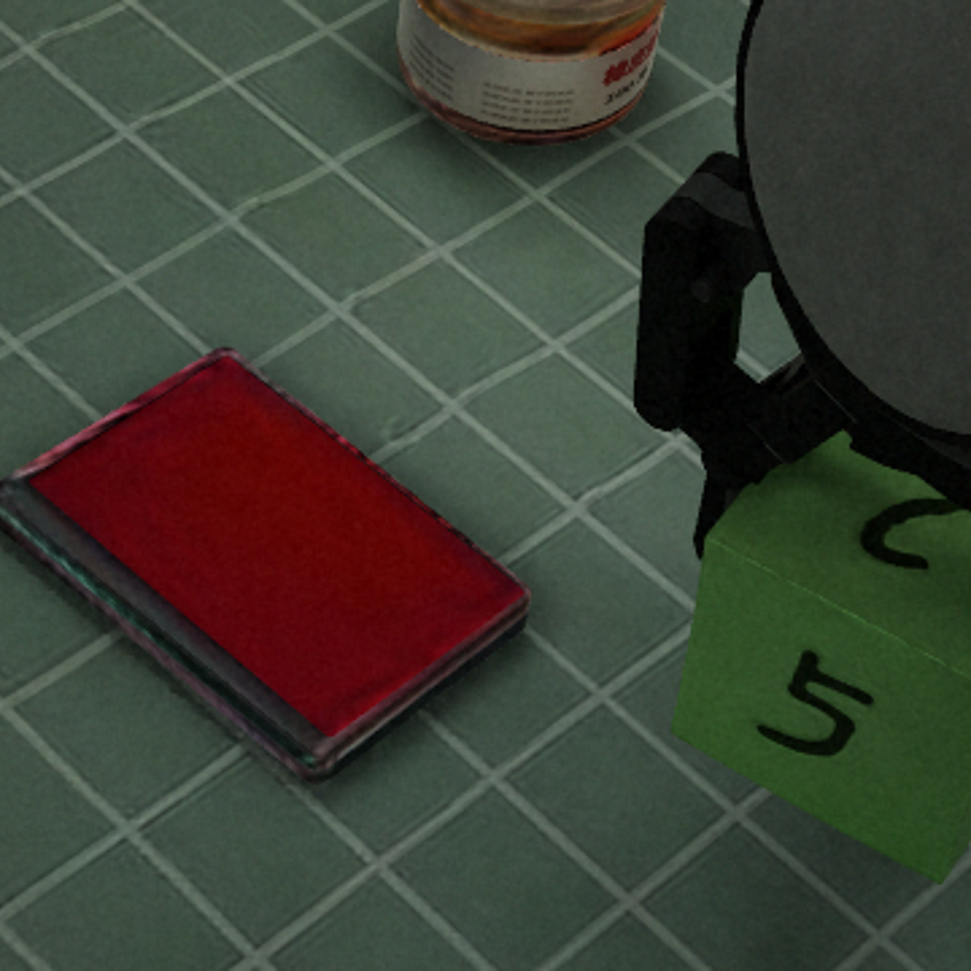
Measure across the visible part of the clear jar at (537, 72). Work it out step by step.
Physical size ≈ 7.5 cm
Edge pixels: (401, 72), (649, 72)
Apparent size = 649 - 401 = 248 px
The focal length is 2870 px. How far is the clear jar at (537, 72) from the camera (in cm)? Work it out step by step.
Depth = focal length × physical size / apparent size = 2870 × 7.5 / 248 = 86.8 cm
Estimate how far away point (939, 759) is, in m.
0.608
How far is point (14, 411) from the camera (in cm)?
77.5
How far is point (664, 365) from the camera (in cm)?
59.9
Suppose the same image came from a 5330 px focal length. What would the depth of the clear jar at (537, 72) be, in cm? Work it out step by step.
Depth = focal length × physical size / apparent size = 5330 × 7.5 / 248 = 161.2 cm
